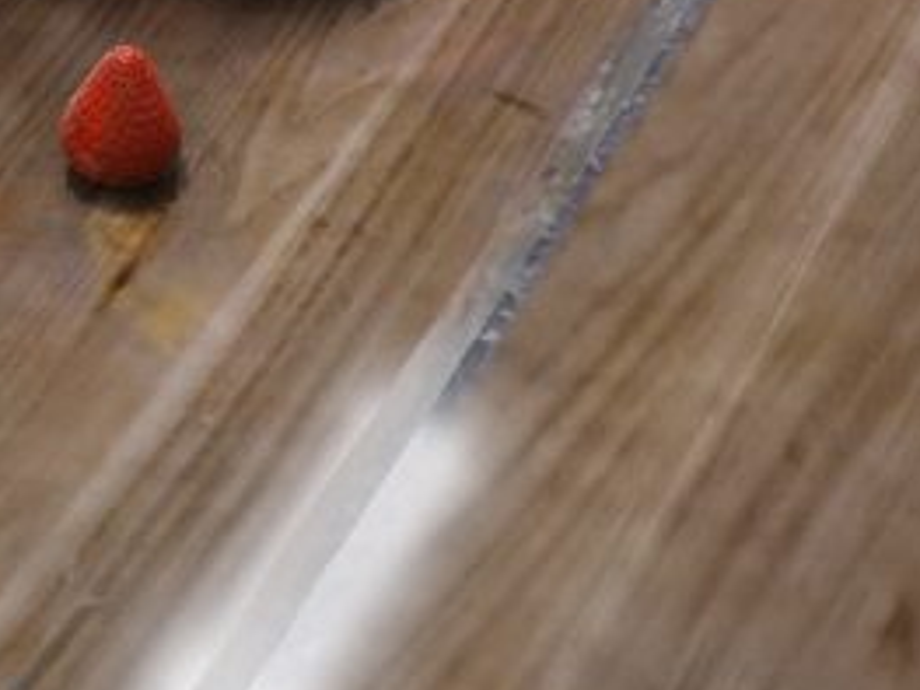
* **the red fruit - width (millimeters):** 44
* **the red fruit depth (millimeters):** 1019
